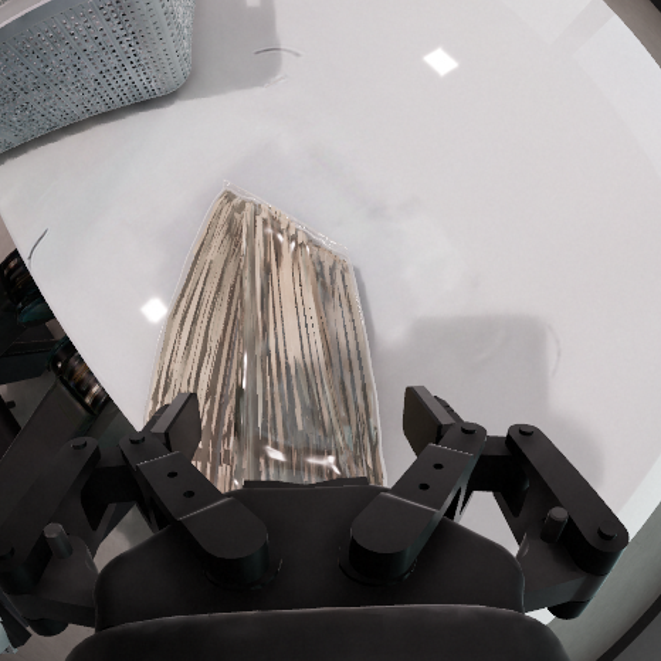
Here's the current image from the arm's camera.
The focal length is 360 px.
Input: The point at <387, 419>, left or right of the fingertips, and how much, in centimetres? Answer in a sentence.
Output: Lining my fingers up with the point at <387, 419> takes a sideways move of 6.0 centimetres right.
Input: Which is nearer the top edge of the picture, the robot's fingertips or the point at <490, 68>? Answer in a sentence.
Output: The point at <490, 68> is nearer the top of the picture than the robot's fingertips.
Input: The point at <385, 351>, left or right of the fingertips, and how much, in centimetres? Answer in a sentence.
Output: Lining my fingers up with the point at <385, 351> takes a sideways move of 5.6 centimetres right.
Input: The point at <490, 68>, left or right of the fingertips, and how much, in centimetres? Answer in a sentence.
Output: Lining my fingers up with the point at <490, 68> takes a sideways move of 16.7 centimetres right.
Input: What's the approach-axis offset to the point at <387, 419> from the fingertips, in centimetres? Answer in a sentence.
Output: Looking down the gripper's axis, the fingertips are behind the point at <387, 419> by 7.3 centimetres.
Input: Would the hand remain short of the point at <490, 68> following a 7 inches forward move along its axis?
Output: no
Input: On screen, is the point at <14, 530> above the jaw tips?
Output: No.
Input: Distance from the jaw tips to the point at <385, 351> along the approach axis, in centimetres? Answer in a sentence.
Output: Along the tool axis, the point at <385, 351> sits beyond the tool tip by 8.2 centimetres.
